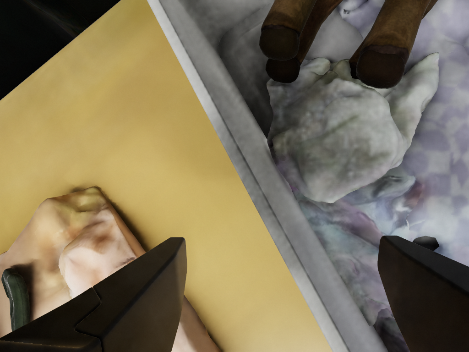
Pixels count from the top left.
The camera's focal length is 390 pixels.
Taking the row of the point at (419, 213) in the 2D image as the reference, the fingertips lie below it.
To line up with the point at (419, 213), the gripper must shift right.
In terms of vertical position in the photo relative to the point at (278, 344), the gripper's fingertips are further up.
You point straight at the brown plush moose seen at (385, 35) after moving 7.0 cm right and 5.9 cm up.
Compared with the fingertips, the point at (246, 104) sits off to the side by 0.8 cm left.
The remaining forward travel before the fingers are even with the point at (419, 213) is 14.1 cm.
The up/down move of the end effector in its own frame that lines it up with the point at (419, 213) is 5.0 cm down.
